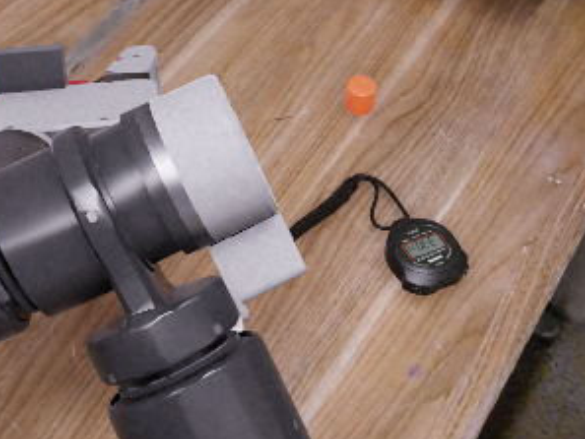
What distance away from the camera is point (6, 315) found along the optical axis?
438 millimetres

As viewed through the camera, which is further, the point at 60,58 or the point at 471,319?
the point at 471,319

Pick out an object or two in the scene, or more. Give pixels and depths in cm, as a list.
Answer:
- black stopwatch (434, 268): 92.4 cm

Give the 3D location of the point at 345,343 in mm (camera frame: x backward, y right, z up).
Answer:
(-901, 41, -94)

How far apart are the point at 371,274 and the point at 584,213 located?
20.0cm

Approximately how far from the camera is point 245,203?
0.43 meters

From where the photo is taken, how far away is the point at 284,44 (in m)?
1.11

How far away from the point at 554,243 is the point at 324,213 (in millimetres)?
195

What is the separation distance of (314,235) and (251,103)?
0.16 metres

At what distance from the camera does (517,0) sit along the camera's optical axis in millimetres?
1167

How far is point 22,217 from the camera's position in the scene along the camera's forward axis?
427 mm

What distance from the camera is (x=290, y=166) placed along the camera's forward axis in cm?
101.1

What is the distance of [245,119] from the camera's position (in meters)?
1.04

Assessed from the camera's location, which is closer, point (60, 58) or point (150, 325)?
point (150, 325)

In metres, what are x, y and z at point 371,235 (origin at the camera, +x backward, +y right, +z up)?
(-0.968, 0.065, -0.013)

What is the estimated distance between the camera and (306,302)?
3.029 ft

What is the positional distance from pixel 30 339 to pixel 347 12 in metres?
0.46
